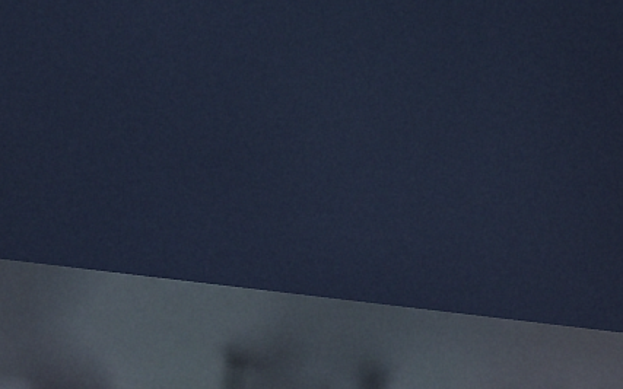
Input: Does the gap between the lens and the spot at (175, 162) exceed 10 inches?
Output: yes
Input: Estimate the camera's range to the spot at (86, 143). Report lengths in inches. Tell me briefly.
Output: Roughly 21 inches from the viewpoint.
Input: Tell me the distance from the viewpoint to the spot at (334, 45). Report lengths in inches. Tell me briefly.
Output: Approximately 21 inches.
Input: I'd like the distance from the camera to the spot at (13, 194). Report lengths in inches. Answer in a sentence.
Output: The camera is 21 inches from the spot at (13, 194).
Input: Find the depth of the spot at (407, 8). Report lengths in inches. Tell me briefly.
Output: 21 inches from the camera.
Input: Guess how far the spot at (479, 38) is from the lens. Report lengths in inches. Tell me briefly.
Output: Depth: 21 inches.
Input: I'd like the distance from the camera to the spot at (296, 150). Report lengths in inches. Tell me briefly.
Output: 21 inches, roughly.
